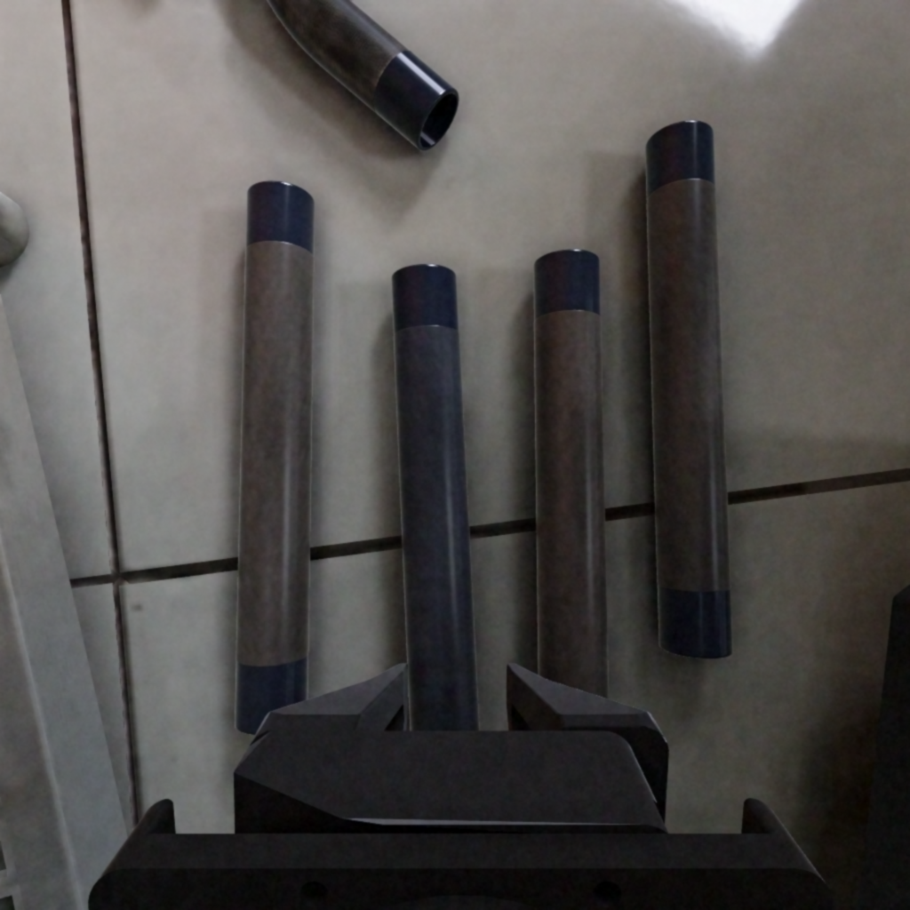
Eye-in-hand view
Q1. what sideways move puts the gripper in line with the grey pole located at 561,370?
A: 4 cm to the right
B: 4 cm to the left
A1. A: 4 cm to the right

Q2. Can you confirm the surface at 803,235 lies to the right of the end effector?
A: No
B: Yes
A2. B: Yes

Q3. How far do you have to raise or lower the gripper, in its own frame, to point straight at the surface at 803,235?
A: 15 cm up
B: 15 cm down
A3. A: 15 cm up

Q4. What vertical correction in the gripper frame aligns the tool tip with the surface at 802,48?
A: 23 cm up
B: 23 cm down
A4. A: 23 cm up

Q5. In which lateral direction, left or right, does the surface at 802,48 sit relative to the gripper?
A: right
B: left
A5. A: right

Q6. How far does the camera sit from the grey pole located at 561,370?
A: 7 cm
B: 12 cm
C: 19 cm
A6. C: 19 cm

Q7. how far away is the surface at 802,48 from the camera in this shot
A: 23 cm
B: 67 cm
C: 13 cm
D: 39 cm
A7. A: 23 cm

